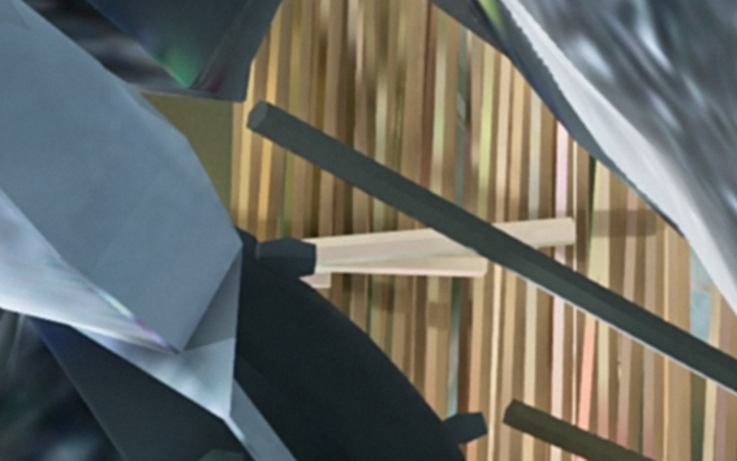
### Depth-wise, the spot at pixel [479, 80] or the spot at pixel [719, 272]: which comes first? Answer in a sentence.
It looks like the spot at pixel [719, 272] is nearer.

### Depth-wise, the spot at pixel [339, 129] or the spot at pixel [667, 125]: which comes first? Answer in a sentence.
It looks like the spot at pixel [667, 125] is nearer.

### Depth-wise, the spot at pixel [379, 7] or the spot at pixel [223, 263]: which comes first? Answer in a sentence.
It looks like the spot at pixel [223, 263] is nearer.

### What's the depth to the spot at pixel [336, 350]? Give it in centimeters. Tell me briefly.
Depth: 52.3 centimetres.

